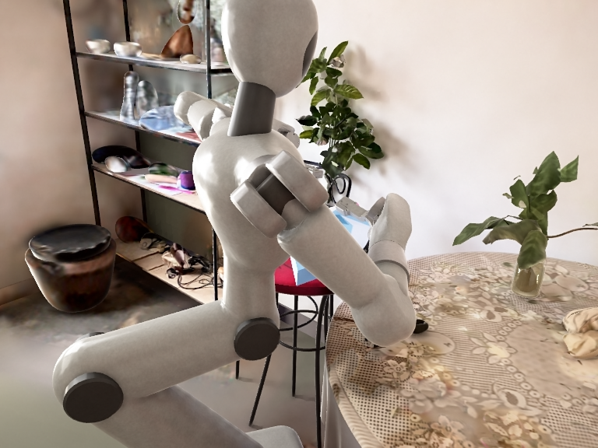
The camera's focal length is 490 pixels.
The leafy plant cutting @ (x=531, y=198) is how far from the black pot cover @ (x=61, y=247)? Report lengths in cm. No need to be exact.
218
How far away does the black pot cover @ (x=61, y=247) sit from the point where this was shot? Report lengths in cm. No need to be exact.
249
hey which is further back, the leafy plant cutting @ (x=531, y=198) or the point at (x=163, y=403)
leafy plant cutting @ (x=531, y=198)
